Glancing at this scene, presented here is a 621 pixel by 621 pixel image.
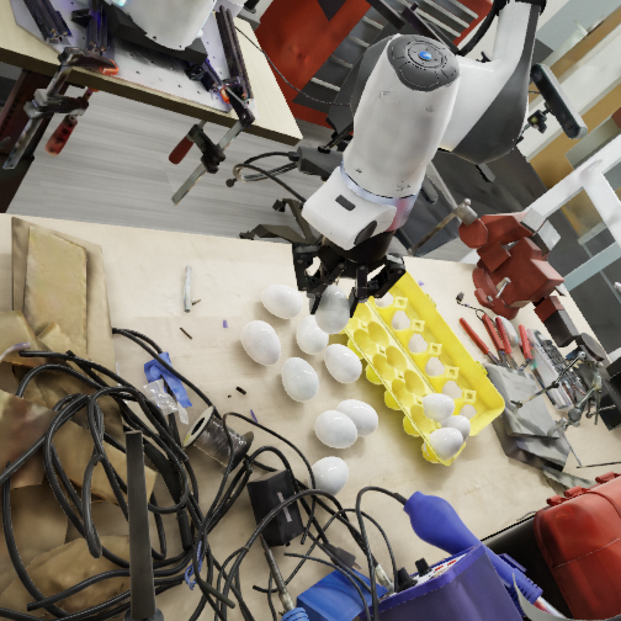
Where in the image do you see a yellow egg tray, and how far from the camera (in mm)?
[407, 365], 1021 mm

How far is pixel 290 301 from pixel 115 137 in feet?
5.79

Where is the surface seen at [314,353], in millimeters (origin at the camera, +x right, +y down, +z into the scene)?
(7, 59, 912)

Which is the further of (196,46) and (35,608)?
(196,46)

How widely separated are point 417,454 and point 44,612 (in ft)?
1.88

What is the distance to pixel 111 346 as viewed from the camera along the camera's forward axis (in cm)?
70.5

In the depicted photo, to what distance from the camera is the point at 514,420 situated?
1.12 m

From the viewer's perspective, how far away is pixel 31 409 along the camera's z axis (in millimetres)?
567

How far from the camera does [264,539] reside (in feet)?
2.30

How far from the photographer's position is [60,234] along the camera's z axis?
73.5cm

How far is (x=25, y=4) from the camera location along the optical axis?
98.9cm

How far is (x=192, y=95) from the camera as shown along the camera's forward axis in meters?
1.15

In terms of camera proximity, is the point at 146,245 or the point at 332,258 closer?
the point at 332,258

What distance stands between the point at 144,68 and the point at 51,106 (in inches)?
6.77

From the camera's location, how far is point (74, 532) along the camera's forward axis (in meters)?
0.60

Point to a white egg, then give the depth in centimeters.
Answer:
(336,308), 81.1 centimeters

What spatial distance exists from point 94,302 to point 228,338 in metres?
0.19

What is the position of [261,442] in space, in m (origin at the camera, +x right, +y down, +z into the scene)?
(-0.058, 0.159, 0.791)

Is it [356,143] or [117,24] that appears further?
[117,24]

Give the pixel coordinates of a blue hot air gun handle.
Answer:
(442, 516)
